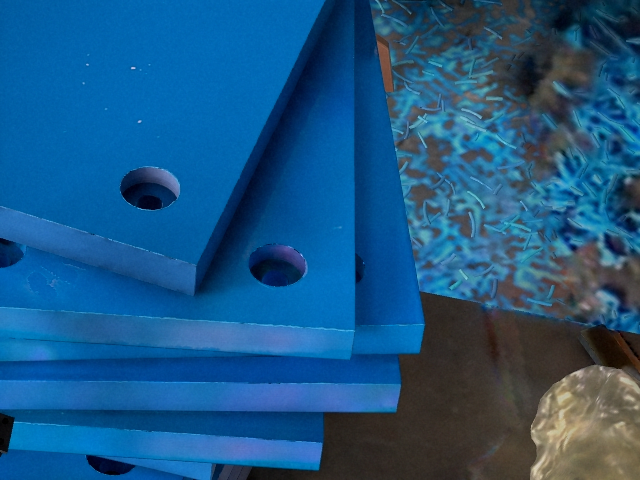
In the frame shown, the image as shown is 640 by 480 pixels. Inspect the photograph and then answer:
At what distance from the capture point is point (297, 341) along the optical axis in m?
1.762

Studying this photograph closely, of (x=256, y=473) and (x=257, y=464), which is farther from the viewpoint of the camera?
(x=256, y=473)

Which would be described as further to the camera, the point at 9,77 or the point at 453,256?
the point at 453,256

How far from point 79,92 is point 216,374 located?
225 millimetres

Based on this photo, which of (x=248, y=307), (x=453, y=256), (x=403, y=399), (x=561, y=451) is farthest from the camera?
(x=453, y=256)

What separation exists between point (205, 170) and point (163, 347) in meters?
0.128

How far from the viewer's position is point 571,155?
331.0 cm

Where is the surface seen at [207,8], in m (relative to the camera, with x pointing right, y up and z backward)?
(-0.083, 0.171, -1.911)

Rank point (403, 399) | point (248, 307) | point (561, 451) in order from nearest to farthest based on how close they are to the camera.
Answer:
point (248, 307), point (561, 451), point (403, 399)

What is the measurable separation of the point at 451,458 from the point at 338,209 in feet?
1.030

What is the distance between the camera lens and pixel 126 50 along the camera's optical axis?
1873 mm

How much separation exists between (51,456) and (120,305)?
167 millimetres

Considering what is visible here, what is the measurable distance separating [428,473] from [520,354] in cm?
15.2

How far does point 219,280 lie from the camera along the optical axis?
1.773 metres

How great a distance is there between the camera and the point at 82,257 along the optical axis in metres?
1.767

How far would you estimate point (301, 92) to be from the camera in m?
1.906

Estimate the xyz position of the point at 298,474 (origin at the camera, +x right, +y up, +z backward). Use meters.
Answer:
(-0.017, -0.184, -2.032)

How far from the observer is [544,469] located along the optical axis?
196.0 cm

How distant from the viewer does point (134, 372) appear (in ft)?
5.886

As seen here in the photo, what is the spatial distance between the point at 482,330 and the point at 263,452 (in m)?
0.386

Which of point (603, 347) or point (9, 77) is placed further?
point (603, 347)

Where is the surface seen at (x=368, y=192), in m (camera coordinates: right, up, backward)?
(0.035, 0.035, -1.888)

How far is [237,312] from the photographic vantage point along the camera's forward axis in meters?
1.755
